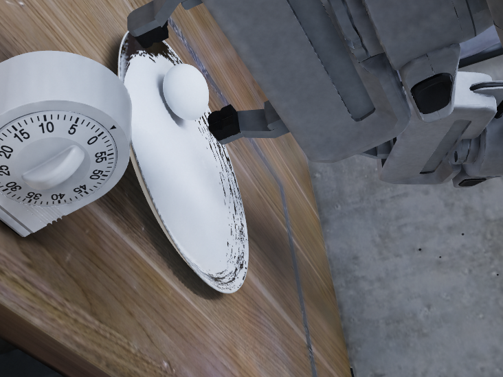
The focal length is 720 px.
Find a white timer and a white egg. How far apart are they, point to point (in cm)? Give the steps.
White timer: pixel (75, 119), depth ≈ 34.6 cm
White egg: pixel (177, 90), depth ≈ 67.9 cm
Gap across the image ≈ 5.7 cm
Depth gap = 67.9 - 34.6 = 33.3 cm
Distance = √(gap across the image² + depth gap²) = √(5.7² + 33.3²) = 33.8 cm
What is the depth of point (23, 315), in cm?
37.7
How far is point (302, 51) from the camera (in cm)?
40.1
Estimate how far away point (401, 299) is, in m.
1.163
